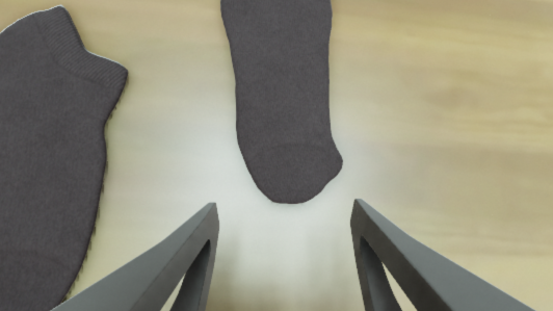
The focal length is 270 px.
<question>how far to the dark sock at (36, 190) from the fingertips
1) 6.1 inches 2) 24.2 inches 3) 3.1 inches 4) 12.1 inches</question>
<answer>1</answer>
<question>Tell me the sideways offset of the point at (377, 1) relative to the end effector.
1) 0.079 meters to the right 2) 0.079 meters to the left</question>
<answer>1</answer>
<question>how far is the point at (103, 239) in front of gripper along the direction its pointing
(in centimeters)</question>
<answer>2.9 centimeters</answer>
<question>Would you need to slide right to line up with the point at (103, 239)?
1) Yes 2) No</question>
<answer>2</answer>
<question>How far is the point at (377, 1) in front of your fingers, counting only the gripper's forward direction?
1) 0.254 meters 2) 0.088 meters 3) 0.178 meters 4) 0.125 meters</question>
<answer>3</answer>
